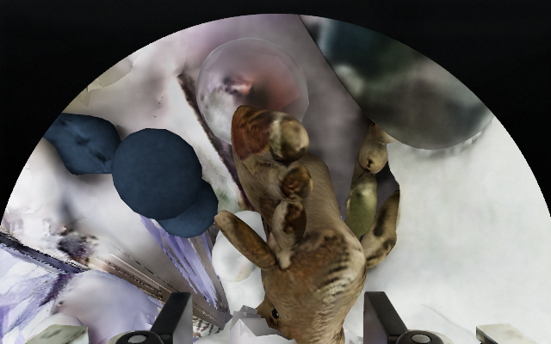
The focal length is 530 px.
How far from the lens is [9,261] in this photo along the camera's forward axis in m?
0.23

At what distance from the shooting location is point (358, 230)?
0.22 meters

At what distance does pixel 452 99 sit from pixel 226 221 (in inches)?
3.69

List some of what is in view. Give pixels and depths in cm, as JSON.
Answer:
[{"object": "brown lumpy figurine", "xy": [290, 193], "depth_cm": 17.3}]

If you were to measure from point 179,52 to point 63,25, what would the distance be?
24.2 cm

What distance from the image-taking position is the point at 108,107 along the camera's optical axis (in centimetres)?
24.9

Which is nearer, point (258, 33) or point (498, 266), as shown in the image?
point (498, 266)

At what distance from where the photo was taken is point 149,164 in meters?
0.21

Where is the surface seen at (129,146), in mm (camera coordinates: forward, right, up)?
(213, -59, 10)

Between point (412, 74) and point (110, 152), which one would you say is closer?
point (412, 74)

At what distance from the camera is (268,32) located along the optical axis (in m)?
0.26

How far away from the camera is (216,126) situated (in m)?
0.21

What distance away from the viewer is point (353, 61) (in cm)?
19.1

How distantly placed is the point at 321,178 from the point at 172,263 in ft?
0.31

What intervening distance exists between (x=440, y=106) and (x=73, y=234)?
6.84 inches

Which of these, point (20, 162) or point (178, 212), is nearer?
point (20, 162)

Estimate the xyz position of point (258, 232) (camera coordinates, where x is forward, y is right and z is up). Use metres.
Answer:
(0.259, -0.008, -0.030)

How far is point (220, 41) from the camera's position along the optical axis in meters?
0.26
